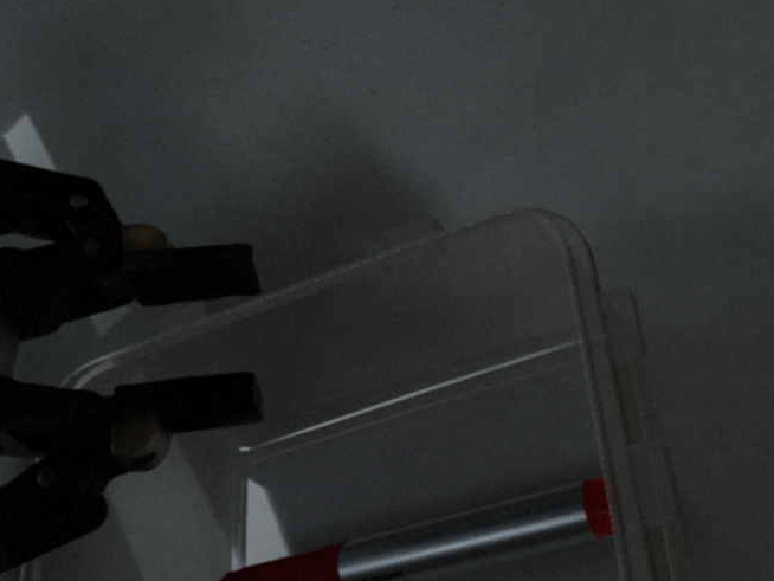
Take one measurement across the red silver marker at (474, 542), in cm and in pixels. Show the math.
Actual span ≈ 1.6 cm
Opposite edges: (467, 511), (480, 566)
Span in the image = √((480 − 467)² + (566 − 511)²) = 57 px
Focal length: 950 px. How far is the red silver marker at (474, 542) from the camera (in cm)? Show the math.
Depth = focal length × actual span ÷ span in the image = 950 × 1.6 ÷ 57 = 26.7 cm
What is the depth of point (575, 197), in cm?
33.6
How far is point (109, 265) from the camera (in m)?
0.279
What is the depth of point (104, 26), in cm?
51.3
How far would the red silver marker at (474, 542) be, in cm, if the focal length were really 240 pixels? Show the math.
Depth = focal length × actual span ÷ span in the image = 240 × 1.6 ÷ 57 = 6.7 cm
